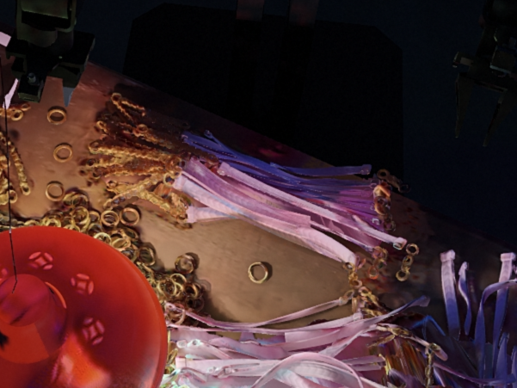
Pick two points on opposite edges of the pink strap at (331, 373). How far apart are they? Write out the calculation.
Real size ≈ 8.6 cm
Opposite edges: (293, 363), (358, 381)
Apparent size = √((358 − 293)² + (381 − 363)²) = 67 px
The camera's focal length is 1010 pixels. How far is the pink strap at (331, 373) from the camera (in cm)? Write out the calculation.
Distance from the camera = focal length × real size / apparent size = 1010 × 8.6 / 67 = 129.6 cm
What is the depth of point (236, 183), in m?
1.430
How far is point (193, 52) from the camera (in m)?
2.203
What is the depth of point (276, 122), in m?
2.038
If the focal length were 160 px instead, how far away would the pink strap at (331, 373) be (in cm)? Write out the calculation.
Distance from the camera = focal length × real size / apparent size = 160 × 8.6 / 67 = 20.5 cm
